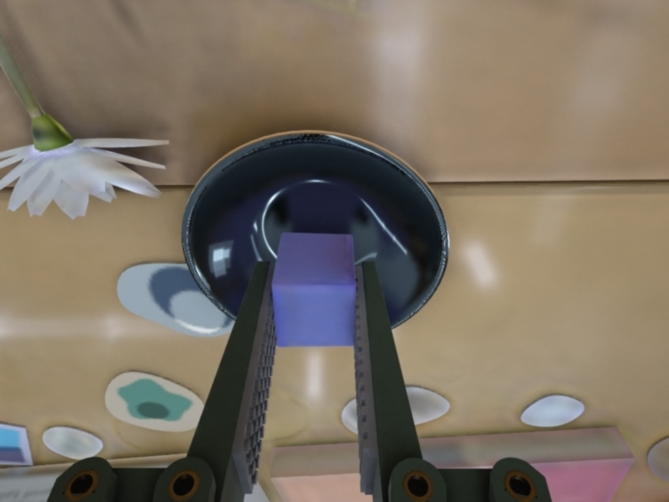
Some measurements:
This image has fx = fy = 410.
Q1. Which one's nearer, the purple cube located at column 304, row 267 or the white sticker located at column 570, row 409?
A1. purple cube

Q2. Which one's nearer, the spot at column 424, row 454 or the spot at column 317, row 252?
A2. spot at column 317, row 252

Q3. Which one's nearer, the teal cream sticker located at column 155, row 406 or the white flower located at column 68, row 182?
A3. white flower

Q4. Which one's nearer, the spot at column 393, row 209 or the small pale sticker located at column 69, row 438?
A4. spot at column 393, row 209

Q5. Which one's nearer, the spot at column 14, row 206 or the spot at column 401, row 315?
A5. spot at column 14, row 206

